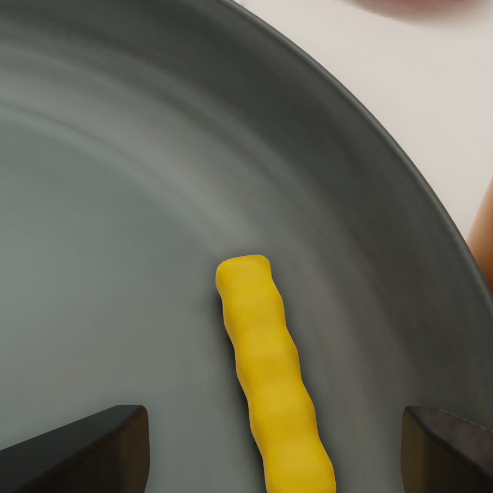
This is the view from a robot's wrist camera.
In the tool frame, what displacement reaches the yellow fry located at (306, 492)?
right 0.5 centimetres, down 1.7 centimetres, forward 1.5 centimetres
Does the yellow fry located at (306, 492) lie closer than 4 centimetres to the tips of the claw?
yes
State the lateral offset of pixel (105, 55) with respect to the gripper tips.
left 4.6 centimetres
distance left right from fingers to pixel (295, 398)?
right 0.3 centimetres
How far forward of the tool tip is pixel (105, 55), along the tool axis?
8.3 centimetres
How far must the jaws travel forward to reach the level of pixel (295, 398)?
2.6 centimetres
